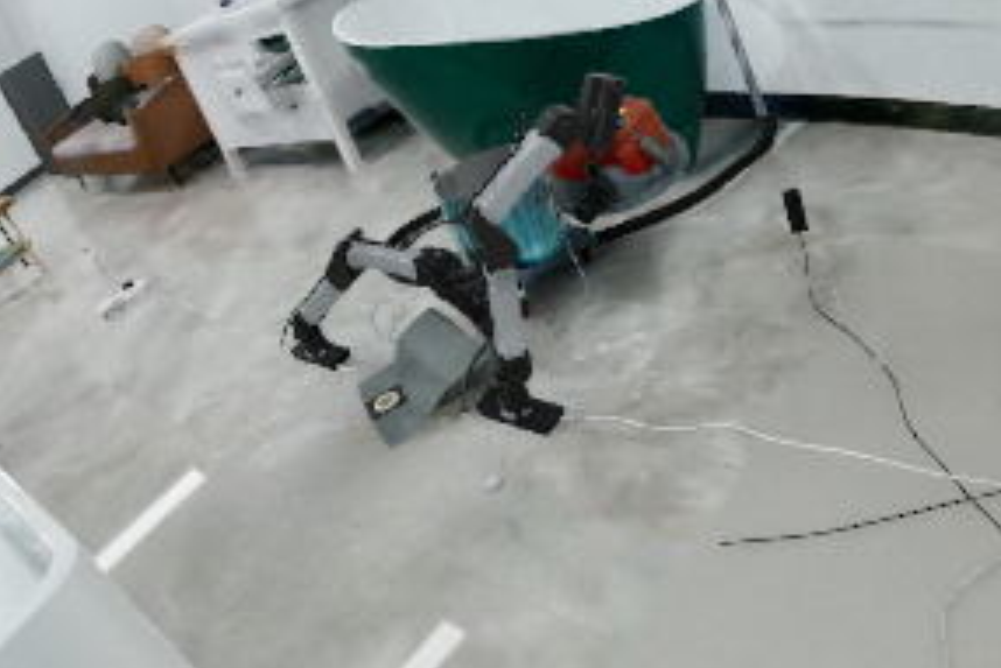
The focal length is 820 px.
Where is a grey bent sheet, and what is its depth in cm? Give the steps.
Position in the image: (428, 340)
Opposite edges: (374, 424), (465, 334)
Span in the image = √((465 - 374)² + (424 - 334)²) = 128 px
Actual span ≈ 28.7 cm
Depth = focal length · actual span / span in the image = 820 · 28.7 / 128 = 183.9 cm
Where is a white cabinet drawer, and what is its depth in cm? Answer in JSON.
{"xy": [253, 78], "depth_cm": 293.8}
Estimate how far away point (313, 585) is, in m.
1.526
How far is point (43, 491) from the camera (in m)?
2.184
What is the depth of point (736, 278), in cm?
180.3
